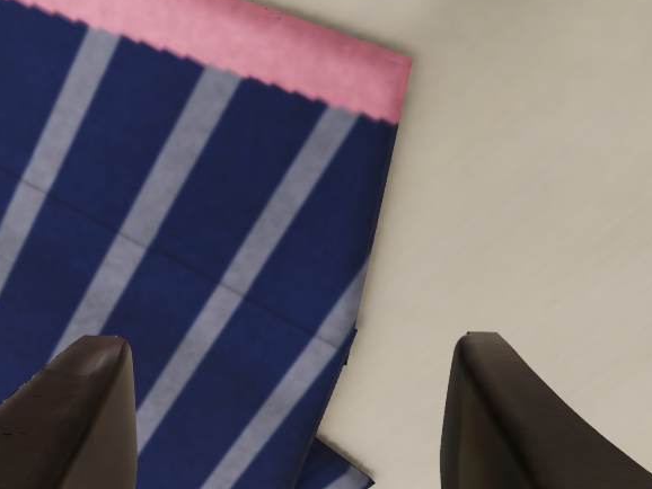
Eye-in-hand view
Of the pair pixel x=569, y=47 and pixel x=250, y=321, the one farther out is pixel x=250, y=321.
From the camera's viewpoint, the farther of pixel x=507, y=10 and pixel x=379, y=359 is pixel x=379, y=359.
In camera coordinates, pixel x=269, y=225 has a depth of 219 mm.
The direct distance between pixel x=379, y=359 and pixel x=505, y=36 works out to 89 mm.
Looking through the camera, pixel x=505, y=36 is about 195 mm away.
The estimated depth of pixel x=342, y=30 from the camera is 199 mm.
